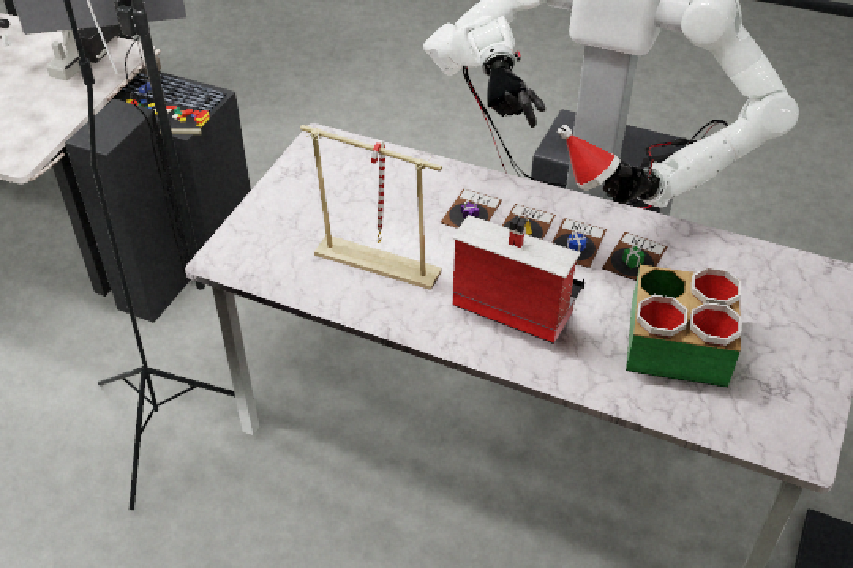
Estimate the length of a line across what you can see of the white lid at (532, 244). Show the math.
Physical size ~ 27.5 cm
Endpoints: (464, 220), (576, 259)
Size in pixels = sqrt((576 - 464)**2 + (259 - 220)**2) = 119 px
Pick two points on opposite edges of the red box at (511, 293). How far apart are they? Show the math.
Physical size ~ 29.3 cm
Endpoints: (453, 283), (574, 304)
Size in pixels = sqrt((574 - 453)**2 + (304 - 283)**2) = 123 px
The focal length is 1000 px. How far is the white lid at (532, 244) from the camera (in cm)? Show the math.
Distance from the camera = focal length * physical size / size in pixels = 1000 * 27.5 / 119 = 231.1 cm
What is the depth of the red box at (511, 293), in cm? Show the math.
Distance from the camera = focal length * physical size / size in pixels = 1000 * 29.3 / 123 = 238.2 cm
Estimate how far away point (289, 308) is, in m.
2.489
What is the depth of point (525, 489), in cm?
293.3
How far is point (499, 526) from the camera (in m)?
2.853
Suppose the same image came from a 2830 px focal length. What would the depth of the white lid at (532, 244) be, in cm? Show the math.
Distance from the camera = focal length * physical size / size in pixels = 2830 * 27.5 / 119 = 654.0 cm
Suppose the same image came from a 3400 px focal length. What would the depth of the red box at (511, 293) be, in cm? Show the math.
Distance from the camera = focal length * physical size / size in pixels = 3400 * 29.3 / 123 = 809.9 cm
